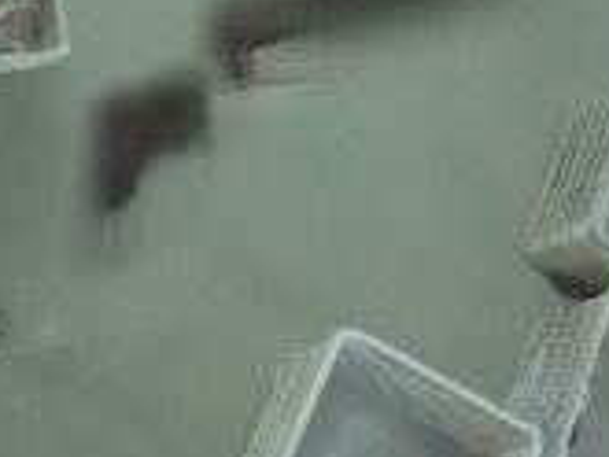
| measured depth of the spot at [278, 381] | 7.5 feet |
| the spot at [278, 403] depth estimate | 7.2 feet |
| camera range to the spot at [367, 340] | 6.7 feet |
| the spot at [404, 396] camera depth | 7.3 feet |
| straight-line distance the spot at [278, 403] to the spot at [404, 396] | 0.8 feet |
